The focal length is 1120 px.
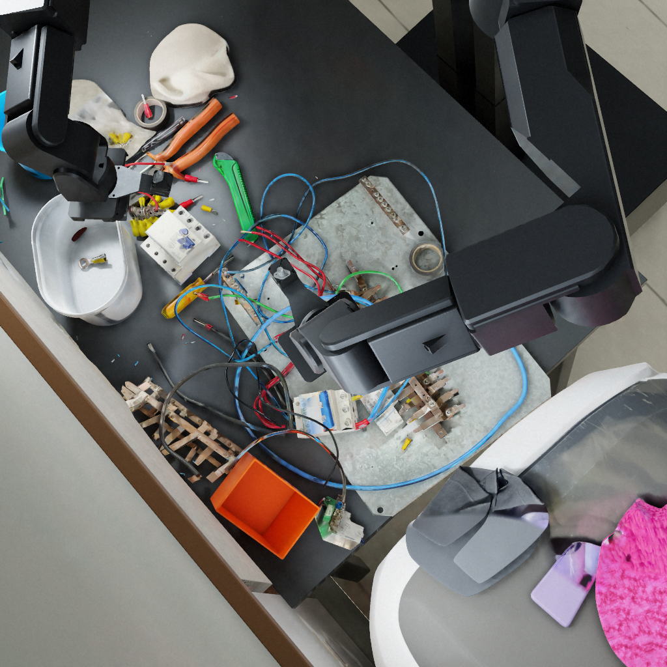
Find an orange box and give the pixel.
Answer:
[240, 501]

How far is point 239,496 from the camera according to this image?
1.564 meters

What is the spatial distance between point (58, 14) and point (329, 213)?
1.629ft

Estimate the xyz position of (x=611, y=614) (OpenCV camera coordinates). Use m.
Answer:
(0.329, 0.332, 1.323)

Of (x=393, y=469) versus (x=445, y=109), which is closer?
(x=393, y=469)

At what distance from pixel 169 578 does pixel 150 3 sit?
3.545 feet

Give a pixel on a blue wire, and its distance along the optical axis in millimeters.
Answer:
(509, 413), 1550 millimeters

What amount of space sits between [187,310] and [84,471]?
59.6cm

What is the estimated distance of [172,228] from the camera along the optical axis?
1633 millimetres

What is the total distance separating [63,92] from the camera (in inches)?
53.76

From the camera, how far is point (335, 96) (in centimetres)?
172.5

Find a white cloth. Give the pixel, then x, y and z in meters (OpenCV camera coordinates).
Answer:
[202,58], at (-0.203, -0.427, 1.741)

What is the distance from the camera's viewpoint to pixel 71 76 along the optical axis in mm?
1378

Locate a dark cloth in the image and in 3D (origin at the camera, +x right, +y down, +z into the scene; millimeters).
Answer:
(469, 544), at (167, 257, 1368)

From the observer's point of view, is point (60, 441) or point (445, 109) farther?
point (445, 109)

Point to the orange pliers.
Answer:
(210, 142)

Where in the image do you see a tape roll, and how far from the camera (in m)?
(165, 120), 1.743 m

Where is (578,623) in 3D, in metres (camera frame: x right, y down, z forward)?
(0.292, 0.346, 1.339)

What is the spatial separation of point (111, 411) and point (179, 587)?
394 millimetres

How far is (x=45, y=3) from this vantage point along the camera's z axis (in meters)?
1.339

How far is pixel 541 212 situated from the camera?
1.632m

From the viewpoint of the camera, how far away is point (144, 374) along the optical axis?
1659 mm

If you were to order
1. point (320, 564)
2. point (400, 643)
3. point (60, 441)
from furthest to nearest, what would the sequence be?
point (320, 564) > point (400, 643) > point (60, 441)
